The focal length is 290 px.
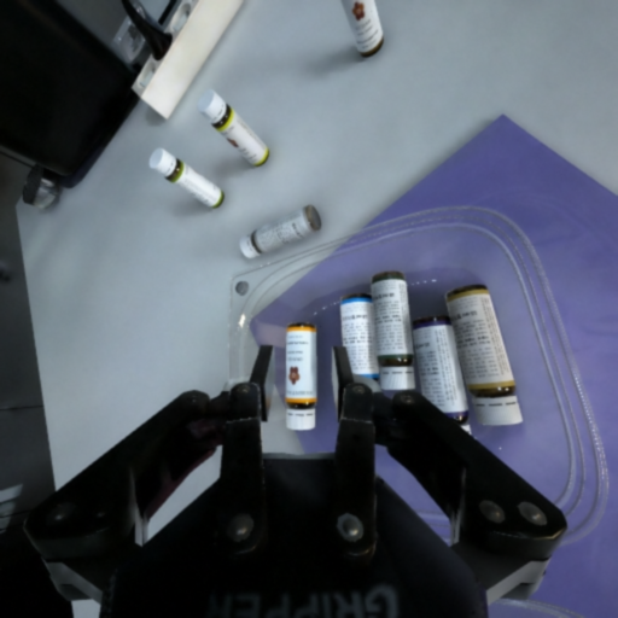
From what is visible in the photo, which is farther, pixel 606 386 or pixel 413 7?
pixel 413 7

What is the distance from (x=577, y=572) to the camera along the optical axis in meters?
0.146

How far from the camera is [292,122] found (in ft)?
0.998

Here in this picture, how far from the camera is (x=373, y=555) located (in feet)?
0.219

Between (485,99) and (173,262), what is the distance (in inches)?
13.63

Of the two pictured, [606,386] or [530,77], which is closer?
[606,386]

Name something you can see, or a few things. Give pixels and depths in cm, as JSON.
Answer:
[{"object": "white bottle", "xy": [478, 371], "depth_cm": 16.1}, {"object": "white power strip", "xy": [198, 18], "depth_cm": 37.3}]

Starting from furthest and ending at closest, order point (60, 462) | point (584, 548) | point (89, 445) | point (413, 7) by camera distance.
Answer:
point (60, 462) > point (89, 445) > point (413, 7) > point (584, 548)

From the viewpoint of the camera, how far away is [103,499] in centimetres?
7.7

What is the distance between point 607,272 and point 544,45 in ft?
0.547

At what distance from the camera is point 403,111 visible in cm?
24.4

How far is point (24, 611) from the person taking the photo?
1.047 metres

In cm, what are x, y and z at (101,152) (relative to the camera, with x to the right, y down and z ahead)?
(-36.8, -27.8, 51.6)

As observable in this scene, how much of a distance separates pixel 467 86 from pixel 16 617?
6.200 ft

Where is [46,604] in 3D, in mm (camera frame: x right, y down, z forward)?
(-987, 1110, 1090)

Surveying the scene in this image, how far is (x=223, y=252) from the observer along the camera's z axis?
31.9cm

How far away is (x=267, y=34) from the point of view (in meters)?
0.352

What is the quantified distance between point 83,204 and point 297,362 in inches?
21.45
